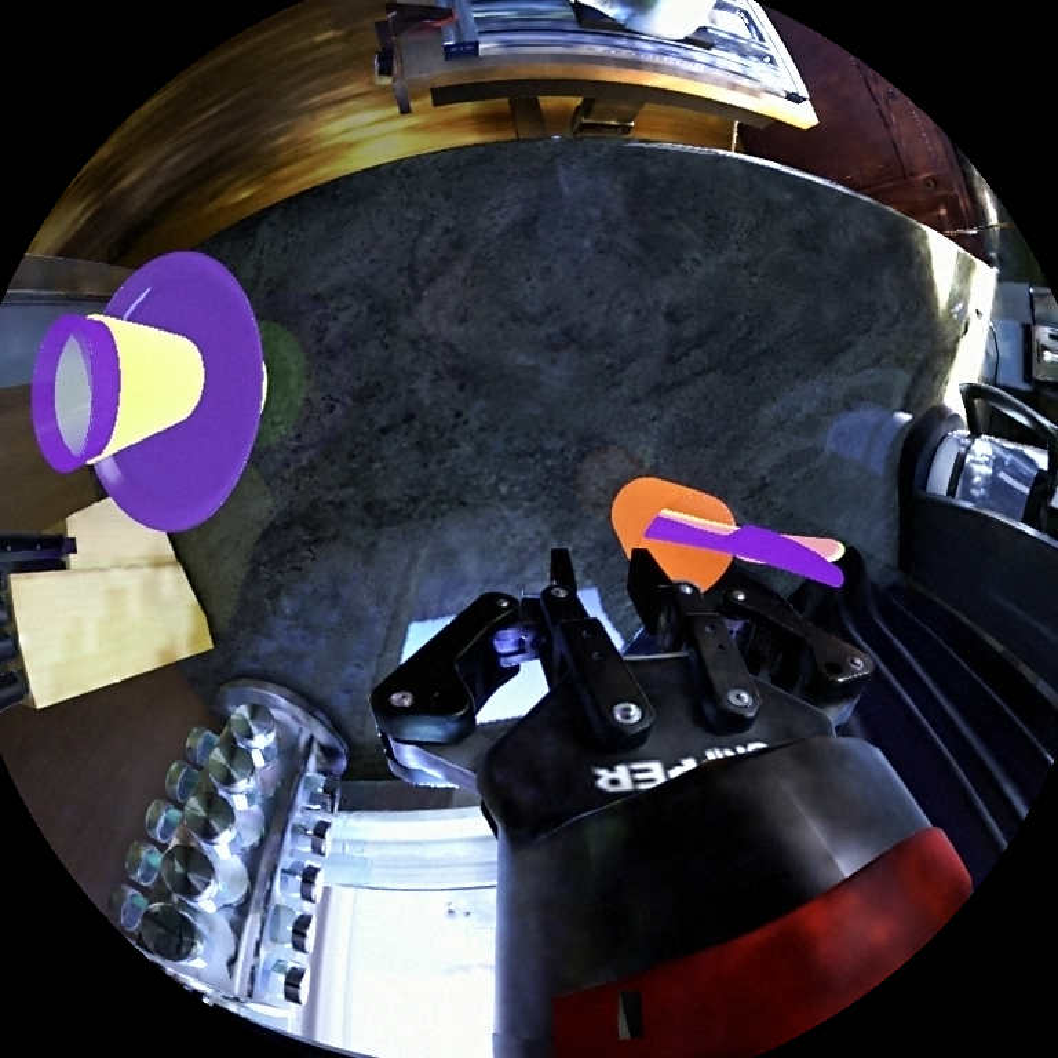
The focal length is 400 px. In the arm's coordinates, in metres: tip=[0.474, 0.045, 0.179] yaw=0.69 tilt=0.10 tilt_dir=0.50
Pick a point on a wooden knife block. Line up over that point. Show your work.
Wooden knife block: pixel (131, 590)
Spot straight below the gripper: (546, 483)
Offset right in the picture ≈ -0.360 m
Offset up in the picture ≈ -0.051 m
Picture right, in the arm's axes = (cos(yaw), sin(yaw)) = (cos(0.69), sin(0.69)) = (0.771, 0.637)
Picture up, in the arm's axes = (-sin(yaw), cos(yaw)) = (-0.637, 0.771)
Move = offset right × picture right + offset up × picture up = -0.360 × (0.771, 0.637) + (-0.051) × (-0.637, 0.771) = (-0.245, -0.269) m
Goal = tip + move = (0.474, 0.045) + (-0.245, -0.269) = (0.229, -0.224) m
Length of the move = √((-0.245)² + (-0.269)²) = 0.364 m
Lined up before moving (within 0.02 m)? 0.364 ≥ 0.02, so no
